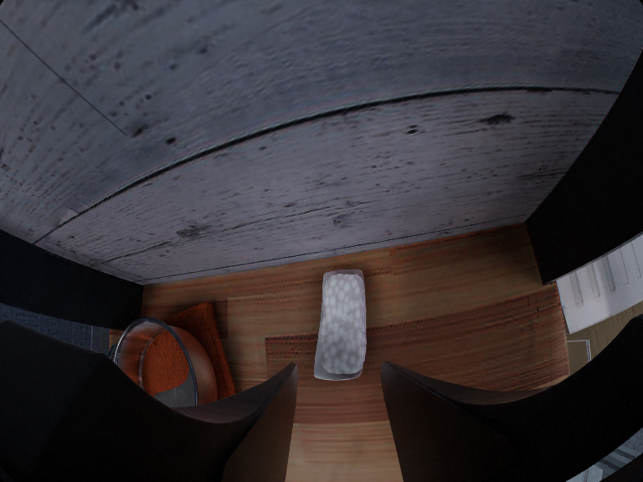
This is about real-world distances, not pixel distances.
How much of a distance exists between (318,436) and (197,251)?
140 mm

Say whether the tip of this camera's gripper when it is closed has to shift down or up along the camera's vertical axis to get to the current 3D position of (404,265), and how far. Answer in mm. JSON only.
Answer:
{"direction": "up", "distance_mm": 44}

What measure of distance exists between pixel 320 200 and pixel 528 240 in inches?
5.76

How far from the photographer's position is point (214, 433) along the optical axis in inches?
1.19

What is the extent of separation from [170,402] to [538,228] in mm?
294

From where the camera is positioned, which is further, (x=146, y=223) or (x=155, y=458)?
(x=146, y=223)

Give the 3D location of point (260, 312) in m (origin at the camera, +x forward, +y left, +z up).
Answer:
(0.185, 0.043, -0.050)

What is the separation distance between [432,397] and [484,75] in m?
0.087

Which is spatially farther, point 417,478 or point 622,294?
point 622,294

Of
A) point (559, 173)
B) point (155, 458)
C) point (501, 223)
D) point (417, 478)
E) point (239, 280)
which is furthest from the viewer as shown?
point (239, 280)

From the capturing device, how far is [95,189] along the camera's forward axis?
8.4 cm

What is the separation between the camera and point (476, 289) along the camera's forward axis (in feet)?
0.496

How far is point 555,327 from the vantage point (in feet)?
0.412

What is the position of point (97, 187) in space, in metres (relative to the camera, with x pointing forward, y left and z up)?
(0.083, 0.090, 0.021)

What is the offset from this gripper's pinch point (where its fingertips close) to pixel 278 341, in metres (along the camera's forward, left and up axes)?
(0.057, 0.037, -0.008)

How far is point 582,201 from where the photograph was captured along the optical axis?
88mm

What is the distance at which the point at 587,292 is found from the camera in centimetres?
12.4

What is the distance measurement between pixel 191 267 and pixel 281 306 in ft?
0.237

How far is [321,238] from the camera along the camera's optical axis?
0.501ft

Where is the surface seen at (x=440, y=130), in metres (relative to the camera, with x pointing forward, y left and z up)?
(0.077, -0.038, 0.035)

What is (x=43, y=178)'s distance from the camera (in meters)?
0.068

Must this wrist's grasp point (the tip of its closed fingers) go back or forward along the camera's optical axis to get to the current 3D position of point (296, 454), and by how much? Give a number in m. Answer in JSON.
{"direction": "forward", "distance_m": 0.026}

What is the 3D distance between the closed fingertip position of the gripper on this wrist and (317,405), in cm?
5.8

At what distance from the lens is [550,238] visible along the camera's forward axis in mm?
124

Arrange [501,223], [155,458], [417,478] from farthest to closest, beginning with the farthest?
[501,223] > [417,478] > [155,458]

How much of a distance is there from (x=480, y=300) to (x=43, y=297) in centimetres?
29.6

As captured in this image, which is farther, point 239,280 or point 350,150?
point 239,280
